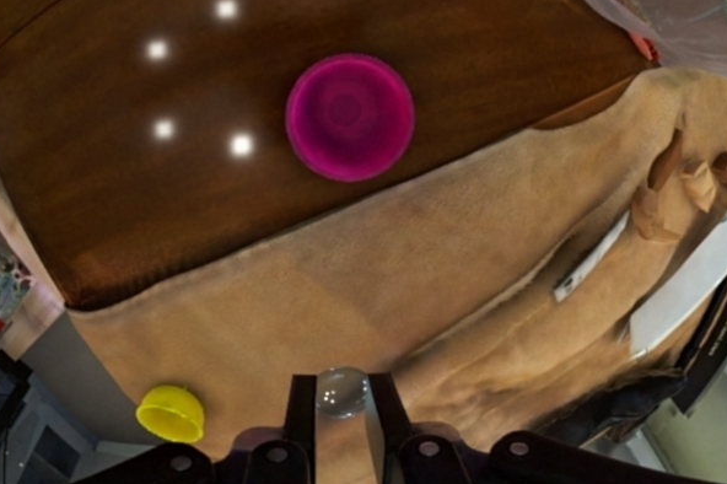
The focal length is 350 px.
Test item: indicate whether the magenta bowl at (353, 139) is located left or right of the gripper.
right
Quick one: fingertip distance to the white box at (673, 306), in cm?
33.7
Fingertips: closer than 16 cm to the yellow bowl at (184, 420)? Write 1 for yes and 0 for no.
0
State the gripper-frame displacement from the fingertips to the black pouch at (597, 405). [cm]
right 32.2, down 18.1, forward 17.7
From the camera's perspective on the wrist, up or down to point at the magenta bowl at (353, 139)?
up
